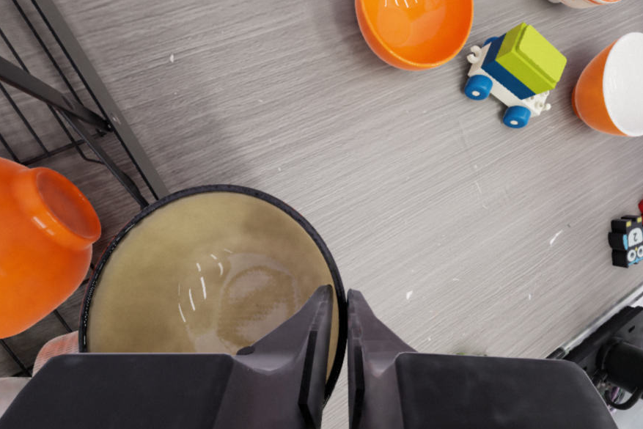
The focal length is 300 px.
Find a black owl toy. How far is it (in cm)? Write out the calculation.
Location: (625, 249)
Edge pixels: (627, 214), (627, 268)
Size in the image = 268 - 214 = 54 px
Actual size ≈ 7.8 cm
Depth = focal length · actual size / size in the image = 300 · 7.8 / 54 = 43.3 cm
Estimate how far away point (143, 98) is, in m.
0.246
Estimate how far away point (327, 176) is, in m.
0.300
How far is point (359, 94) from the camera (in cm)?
30.4
